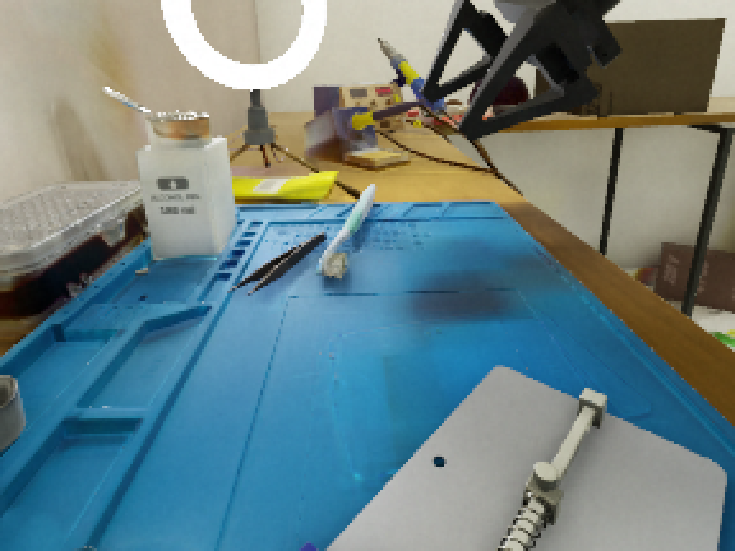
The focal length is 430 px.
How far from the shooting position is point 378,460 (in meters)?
0.167

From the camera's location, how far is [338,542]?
0.140 meters

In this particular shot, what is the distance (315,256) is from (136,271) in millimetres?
122

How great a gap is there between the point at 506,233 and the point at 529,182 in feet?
4.339

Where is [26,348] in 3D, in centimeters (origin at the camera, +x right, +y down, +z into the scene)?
(-16.4, 3.0, 21.2)

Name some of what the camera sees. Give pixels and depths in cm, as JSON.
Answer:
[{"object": "clear-lidded plastic case", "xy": [31, 248], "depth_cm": 22.1}, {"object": "white bottle", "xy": [187, 177], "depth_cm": 28.7}]

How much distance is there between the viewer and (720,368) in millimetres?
209

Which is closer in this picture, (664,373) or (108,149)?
(664,373)

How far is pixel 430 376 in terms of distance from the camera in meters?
0.205

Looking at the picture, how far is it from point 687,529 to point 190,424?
0.168m

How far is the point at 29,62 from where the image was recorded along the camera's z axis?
348mm

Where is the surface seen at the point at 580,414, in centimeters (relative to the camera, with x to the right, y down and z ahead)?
(7.7, 4.6, 17.0)

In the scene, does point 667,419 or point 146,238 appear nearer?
point 667,419

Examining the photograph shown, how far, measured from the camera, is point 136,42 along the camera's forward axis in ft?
1.719

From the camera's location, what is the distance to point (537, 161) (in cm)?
150.7

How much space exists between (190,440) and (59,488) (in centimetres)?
4.2

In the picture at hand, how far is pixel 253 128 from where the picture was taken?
0.446 meters
